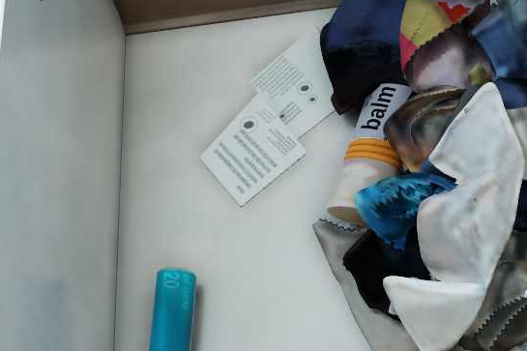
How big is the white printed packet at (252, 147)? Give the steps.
Real size ~ 5.4 cm
Edges: (215, 179), (283, 123)
Size in pixels = sqrt((283 - 215)**2 + (179 - 123)**2) = 88 px
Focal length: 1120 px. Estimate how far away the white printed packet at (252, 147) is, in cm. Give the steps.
Depth = focal length * real size / size in pixels = 1120 * 5.4 / 88 = 68.7 cm
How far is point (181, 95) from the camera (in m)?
0.724
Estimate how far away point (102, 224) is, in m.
0.664
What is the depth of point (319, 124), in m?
0.684
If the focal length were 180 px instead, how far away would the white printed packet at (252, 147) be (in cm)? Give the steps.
Depth = focal length * real size / size in pixels = 180 * 5.4 / 88 = 11.0 cm
